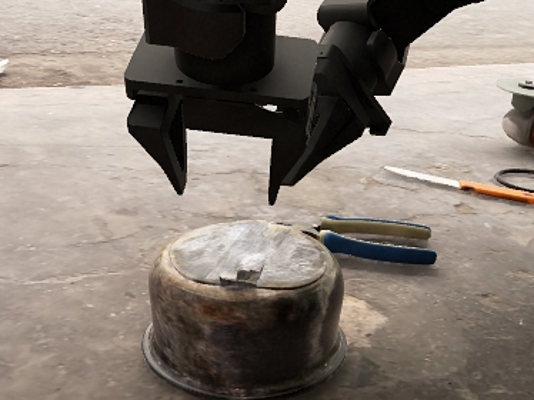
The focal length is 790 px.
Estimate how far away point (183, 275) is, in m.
0.57
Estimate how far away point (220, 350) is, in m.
0.57
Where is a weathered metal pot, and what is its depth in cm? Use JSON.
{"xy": [204, 340], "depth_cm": 56.7}
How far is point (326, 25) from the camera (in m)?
0.68
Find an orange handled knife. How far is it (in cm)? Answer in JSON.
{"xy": [471, 187], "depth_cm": 101.4}
